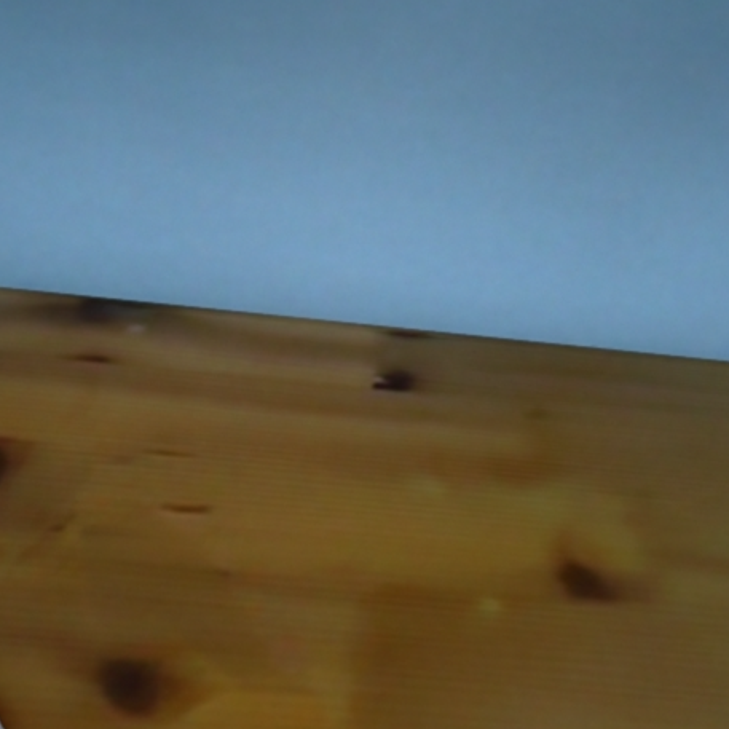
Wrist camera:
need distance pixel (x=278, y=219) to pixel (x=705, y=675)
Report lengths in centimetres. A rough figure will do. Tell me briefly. Straight line: 27 centimetres.
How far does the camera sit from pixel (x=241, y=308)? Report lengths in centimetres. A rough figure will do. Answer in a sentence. It's roughly 38 centimetres from the lens.
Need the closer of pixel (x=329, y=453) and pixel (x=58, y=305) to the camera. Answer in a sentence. Pixel (x=329, y=453) is closer to the camera.
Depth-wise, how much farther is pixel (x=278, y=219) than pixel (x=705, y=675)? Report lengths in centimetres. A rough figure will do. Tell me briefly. 12 centimetres behind.
